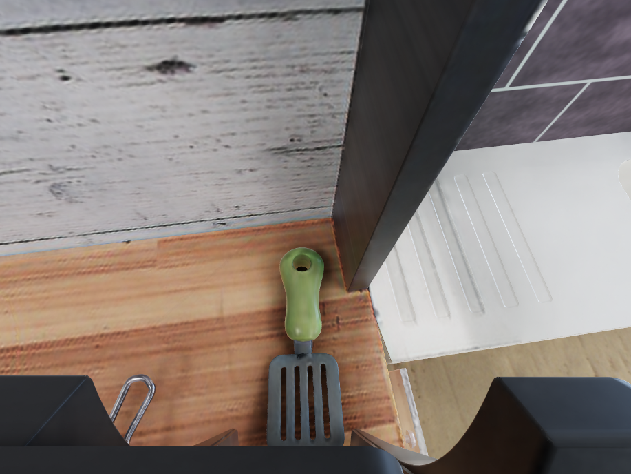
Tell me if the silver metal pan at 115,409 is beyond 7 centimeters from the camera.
Yes
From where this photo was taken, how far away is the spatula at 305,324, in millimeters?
158 millimeters
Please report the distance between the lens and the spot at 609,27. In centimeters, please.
15.8 centimeters
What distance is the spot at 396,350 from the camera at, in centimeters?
17.1 centimeters
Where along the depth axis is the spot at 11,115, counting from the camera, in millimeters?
104 millimeters
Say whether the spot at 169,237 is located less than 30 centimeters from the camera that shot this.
Yes
